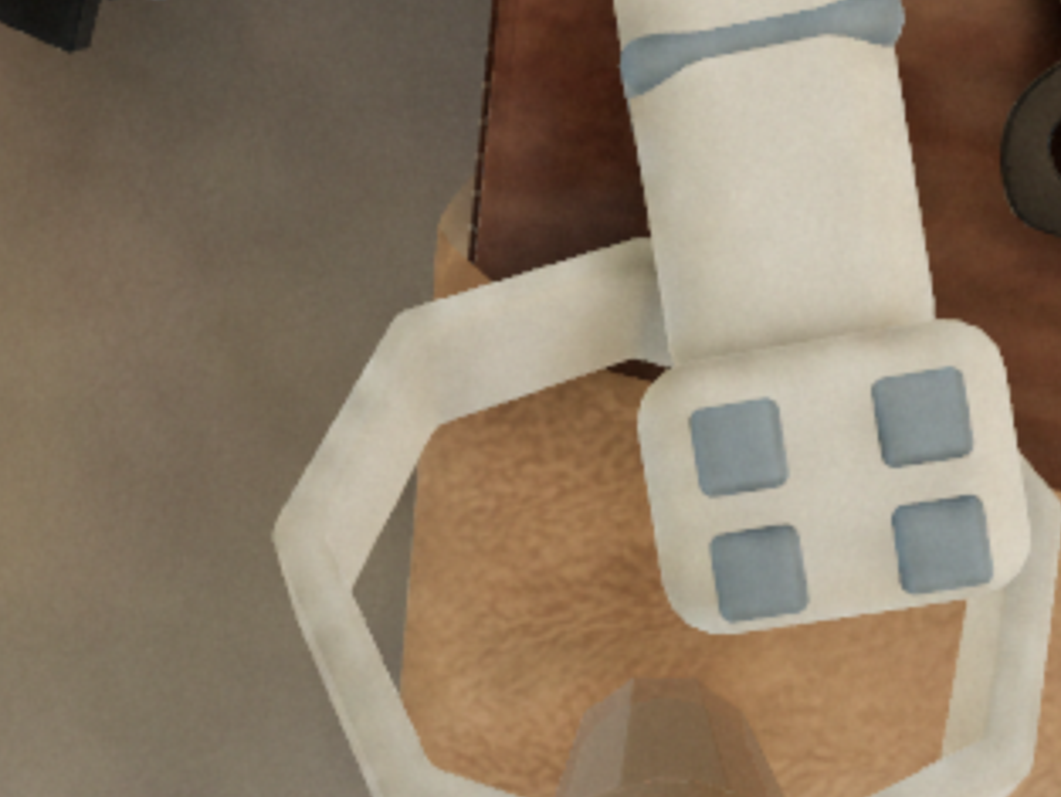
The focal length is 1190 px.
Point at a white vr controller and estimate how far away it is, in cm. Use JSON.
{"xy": [771, 86], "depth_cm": 13.5}
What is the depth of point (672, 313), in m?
0.142
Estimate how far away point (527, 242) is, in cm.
18.5
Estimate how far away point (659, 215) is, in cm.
14.1
